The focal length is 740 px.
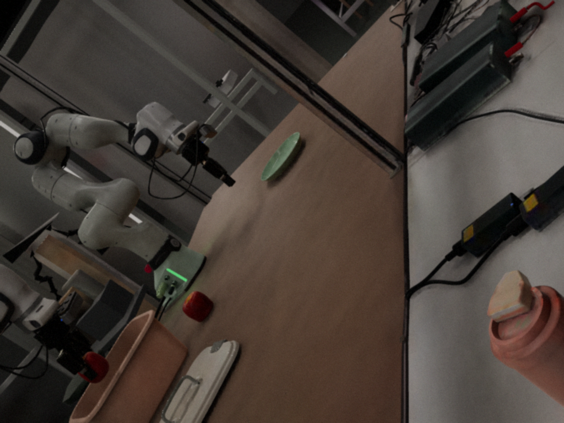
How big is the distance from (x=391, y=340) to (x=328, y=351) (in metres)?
0.18

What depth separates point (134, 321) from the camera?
6.771 ft

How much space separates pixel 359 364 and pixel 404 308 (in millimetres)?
112

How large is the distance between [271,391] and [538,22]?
0.87m

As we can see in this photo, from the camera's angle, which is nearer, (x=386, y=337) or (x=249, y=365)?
(x=386, y=337)

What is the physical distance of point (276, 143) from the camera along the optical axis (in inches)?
106.57

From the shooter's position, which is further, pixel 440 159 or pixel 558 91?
pixel 440 159

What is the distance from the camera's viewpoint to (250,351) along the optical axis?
160.1 cm

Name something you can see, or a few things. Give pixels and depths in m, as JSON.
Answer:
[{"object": "green plate", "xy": [268, 173], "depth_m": 2.447}, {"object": "power supply", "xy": [422, 125], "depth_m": 1.463}, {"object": "apple", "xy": [199, 303], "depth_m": 2.012}]

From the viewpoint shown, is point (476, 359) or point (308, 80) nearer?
point (476, 359)

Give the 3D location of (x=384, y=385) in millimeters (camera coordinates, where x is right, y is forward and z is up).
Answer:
(147, 1070, -251)

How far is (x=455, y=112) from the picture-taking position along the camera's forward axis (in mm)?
1428

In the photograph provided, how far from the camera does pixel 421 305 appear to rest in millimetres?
1130

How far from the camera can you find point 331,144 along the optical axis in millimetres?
2094

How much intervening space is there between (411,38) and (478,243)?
117.0cm

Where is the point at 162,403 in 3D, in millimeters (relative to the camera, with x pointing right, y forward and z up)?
(-304, 1884, -487)

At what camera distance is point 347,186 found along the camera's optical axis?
1.75 metres

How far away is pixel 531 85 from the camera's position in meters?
1.29
